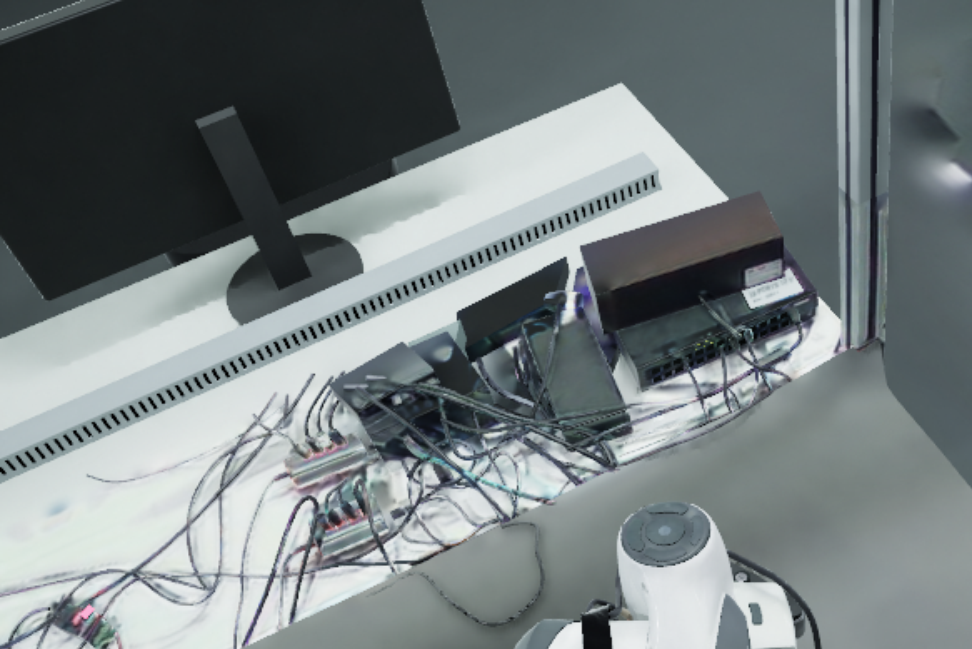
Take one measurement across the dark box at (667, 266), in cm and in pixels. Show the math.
True span ≈ 25.1 cm
Edges: (590, 290), (781, 231)
Span in the image = sqrt((781 - 590)^2 + (290 - 231)^2) = 200 px
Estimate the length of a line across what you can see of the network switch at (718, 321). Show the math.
True span ≈ 26.3 cm
Edges: (628, 367), (808, 277)
Span in the image = sqrt((808 - 628)^2 + (367 - 277)^2) = 201 px
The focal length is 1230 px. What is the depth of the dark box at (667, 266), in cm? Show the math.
Distance from the camera = focal length * true span / span in the image = 1230 * 25.1 / 200 = 154.4 cm
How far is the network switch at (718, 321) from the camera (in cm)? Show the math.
Distance from the camera = focal length * true span / span in the image = 1230 * 26.3 / 201 = 160.9 cm
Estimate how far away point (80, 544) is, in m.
1.502
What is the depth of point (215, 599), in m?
1.419
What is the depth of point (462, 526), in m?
1.441
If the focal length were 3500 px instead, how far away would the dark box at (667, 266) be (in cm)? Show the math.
Distance from the camera = focal length * true span / span in the image = 3500 * 25.1 / 200 = 439.2 cm
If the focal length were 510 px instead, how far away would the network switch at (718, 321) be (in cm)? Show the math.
Distance from the camera = focal length * true span / span in the image = 510 * 26.3 / 201 = 66.7 cm
